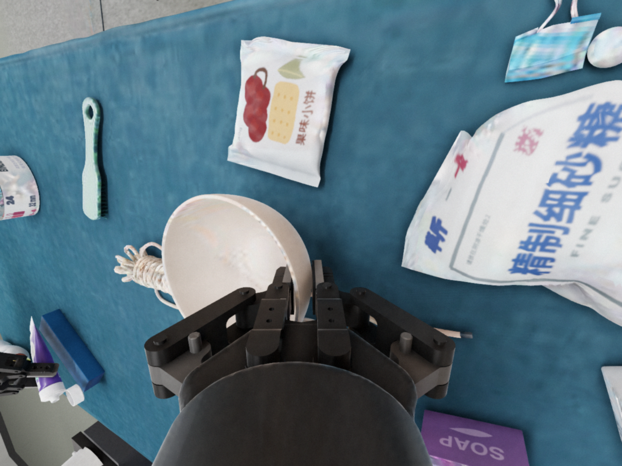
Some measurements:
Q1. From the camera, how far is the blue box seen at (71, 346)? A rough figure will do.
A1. 21 in

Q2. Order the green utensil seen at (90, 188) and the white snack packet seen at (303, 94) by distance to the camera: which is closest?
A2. the white snack packet

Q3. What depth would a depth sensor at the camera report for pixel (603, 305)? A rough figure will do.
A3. 6 in

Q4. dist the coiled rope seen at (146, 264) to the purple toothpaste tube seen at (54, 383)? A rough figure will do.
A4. 14 in

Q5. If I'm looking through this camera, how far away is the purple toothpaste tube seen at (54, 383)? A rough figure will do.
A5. 20 in

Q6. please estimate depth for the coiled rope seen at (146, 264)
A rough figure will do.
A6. 14 in

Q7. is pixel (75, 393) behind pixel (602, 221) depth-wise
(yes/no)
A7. yes

